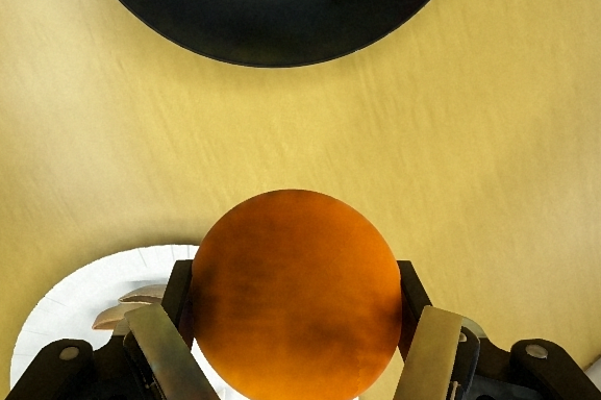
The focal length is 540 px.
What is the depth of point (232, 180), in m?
0.319
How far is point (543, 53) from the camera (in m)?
0.293
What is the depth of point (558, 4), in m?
0.284
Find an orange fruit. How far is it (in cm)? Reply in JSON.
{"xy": [335, 315], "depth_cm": 15.0}
